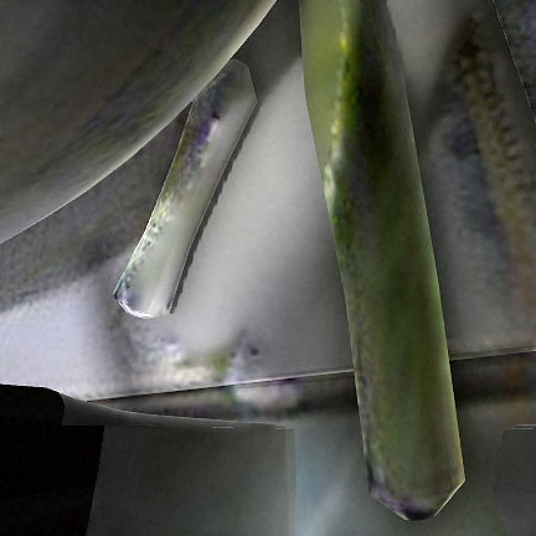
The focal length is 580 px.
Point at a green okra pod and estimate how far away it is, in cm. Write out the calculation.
Position in the image: (422, 386)
Endpoints: (338, 263), (432, 248)
Apparent span = sqrt((432 - 338)^2 + (263 - 248)^2) = 95 px
True span ≈ 1.8 cm
Depth = focal length * true span / apparent span = 580 * 1.8 / 95 = 11.0 cm
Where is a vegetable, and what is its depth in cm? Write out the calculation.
Position in the image: (185, 211)
Endpoints: (135, 316), (241, 62)
Apparent span = sqrt((241 - 135)^2 + (316 - 62)^2) = 275 px
True span ≈ 6.3 cm
Depth = focal length * true span / apparent span = 580 * 6.3 / 275 = 13.3 cm
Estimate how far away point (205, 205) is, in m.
0.137
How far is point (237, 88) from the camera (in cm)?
13.1
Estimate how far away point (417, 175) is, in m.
0.112
